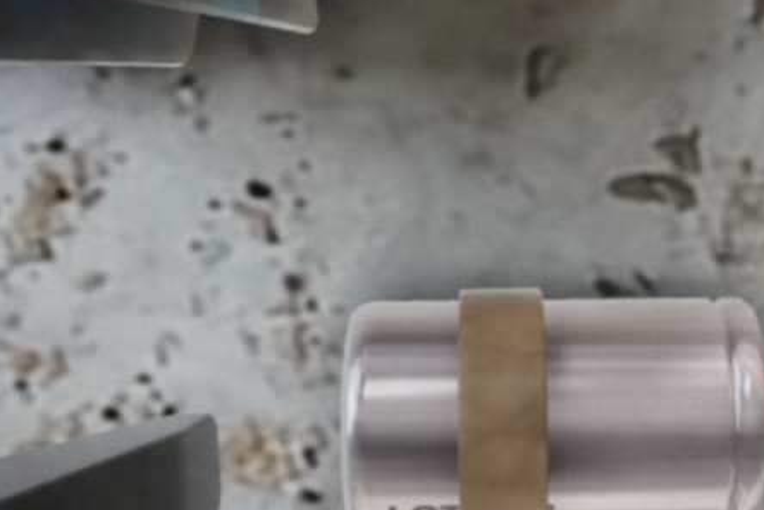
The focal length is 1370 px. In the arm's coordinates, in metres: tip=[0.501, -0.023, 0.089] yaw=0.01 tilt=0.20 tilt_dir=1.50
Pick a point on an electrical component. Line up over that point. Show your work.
Electrical component: at (603, 448)
Spot straight below the gripper: (520, 421)
Gap right in the picture ~ 0.009 m
Gap up in the picture ~ -0.003 m
Picture right, in the arm's axes = (cos(yaw), sin(yaw)) = (cos(0.01), sin(0.01)) = (1.000, 0.010)
Picture up, in the arm's axes = (-sin(yaw), cos(yaw)) = (-0.010, 1.000)
Move = gap right * picture right + gap up * picture up = 0.009 * (1.000, 0.010) + (-0.003) * (-0.010, 1.000) = (0.009, -0.003) m
New position = tip + move = (0.501, -0.023) + (0.009, -0.003) = (0.510, -0.026) m
Distance to move = sqrt(0.009**2 + (-0.003)**2) = 0.009 m
Lined up already (within 0.02 m)? 0.009 < 0.02, so yes
